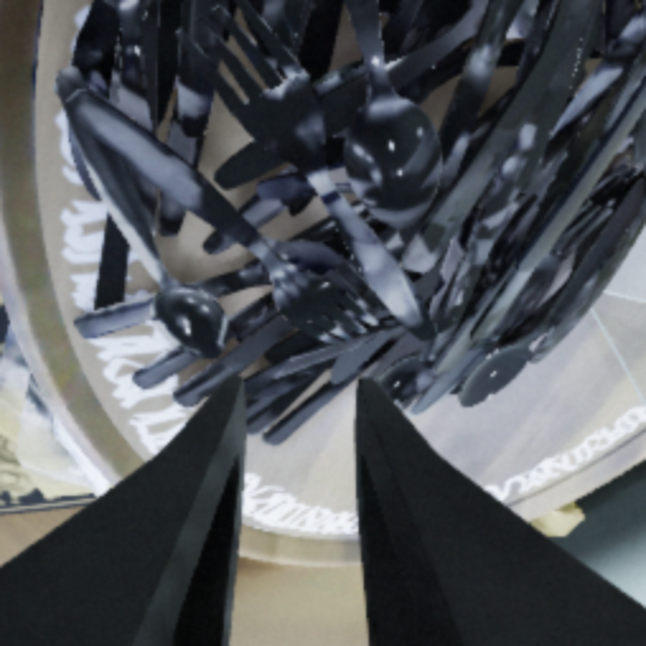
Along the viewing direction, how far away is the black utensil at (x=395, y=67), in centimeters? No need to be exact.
It's 17 cm away.
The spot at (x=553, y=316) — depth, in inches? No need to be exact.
The depth is 11 in.
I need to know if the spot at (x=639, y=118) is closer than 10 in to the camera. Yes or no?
yes
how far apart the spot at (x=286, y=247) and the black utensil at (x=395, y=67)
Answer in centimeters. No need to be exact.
It's about 9 cm.
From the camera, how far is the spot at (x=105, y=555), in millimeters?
About 57 mm from the camera.
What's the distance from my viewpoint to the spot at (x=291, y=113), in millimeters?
182 mm, roughly.
